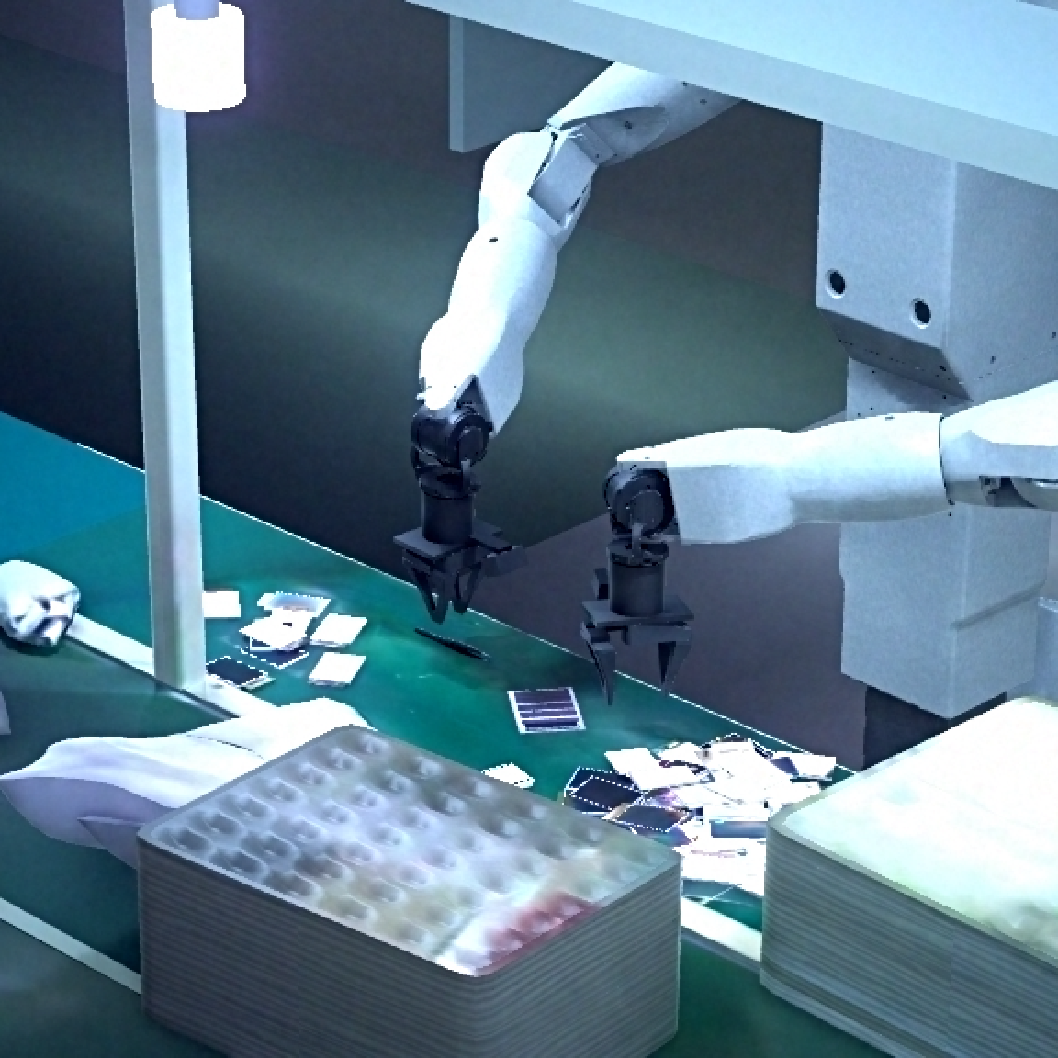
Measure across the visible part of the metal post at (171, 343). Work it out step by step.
Actual size ≈ 5.5 cm
Opposite edges: (139, 345), (192, 343)
Size in pixels = √((192 − 139)² + (345 − 343)²) = 53 px
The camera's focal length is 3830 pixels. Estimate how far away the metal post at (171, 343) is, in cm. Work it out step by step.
Depth = focal length × actual size ÷ size in pixels = 3830 × 5.5 ÷ 53 = 397.5 cm
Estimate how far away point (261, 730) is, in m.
3.96
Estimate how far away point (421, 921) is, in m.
3.31
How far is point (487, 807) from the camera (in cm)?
350.0
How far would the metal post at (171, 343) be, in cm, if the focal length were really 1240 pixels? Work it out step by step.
Depth = focal length × actual size ÷ size in pixels = 1240 × 5.5 ÷ 53 = 128.7 cm
